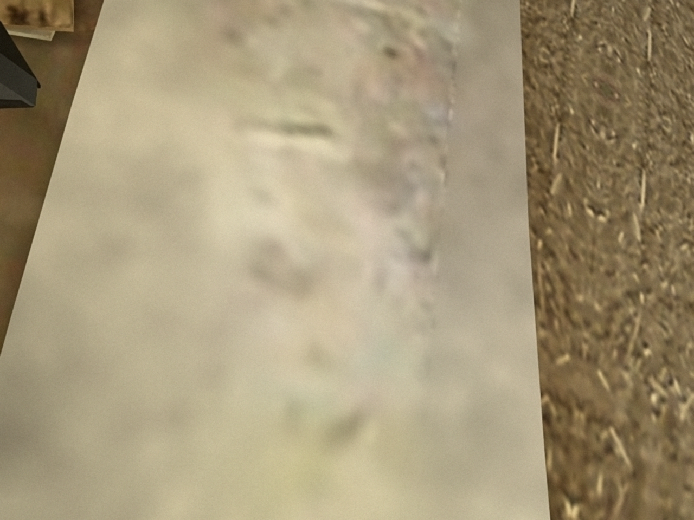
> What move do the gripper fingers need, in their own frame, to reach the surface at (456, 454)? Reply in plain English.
11.2 centimeters to the right, 3.7 centimeters down and 5.8 centimeters forward in the hand's frame.
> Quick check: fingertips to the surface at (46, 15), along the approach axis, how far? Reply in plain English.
I'd say 6.6 centimeters.
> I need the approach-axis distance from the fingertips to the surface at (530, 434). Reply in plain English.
6.9 centimeters ahead.
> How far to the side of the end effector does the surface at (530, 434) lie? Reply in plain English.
That's 13.8 centimeters to the right.
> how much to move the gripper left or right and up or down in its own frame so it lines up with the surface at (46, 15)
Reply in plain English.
In the gripper's own frame, pointing the fingers straight at the surface at (46, 15) calls for a shift of 4.2 centimeters to the left and 12.6 centimeters up.
